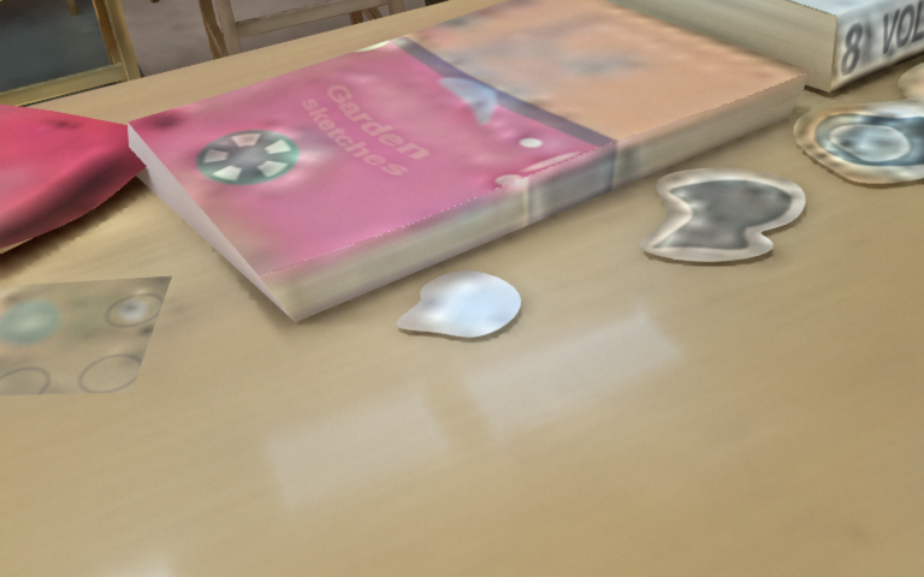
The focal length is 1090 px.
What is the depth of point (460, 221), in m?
0.37
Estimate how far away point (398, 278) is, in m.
0.36
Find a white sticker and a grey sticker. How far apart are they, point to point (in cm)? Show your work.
White sticker: pixel (462, 298), depth ≈ 34.7 cm
Grey sticker: pixel (730, 210), depth ≈ 37.5 cm
Offset across the image ≈ 9.7 cm
Depth offset = 37.5 - 34.7 = 2.8 cm
Distance = √(offset across the image² + depth offset²) = √(9.7² + 2.8²) = 10.1 cm
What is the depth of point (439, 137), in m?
0.41
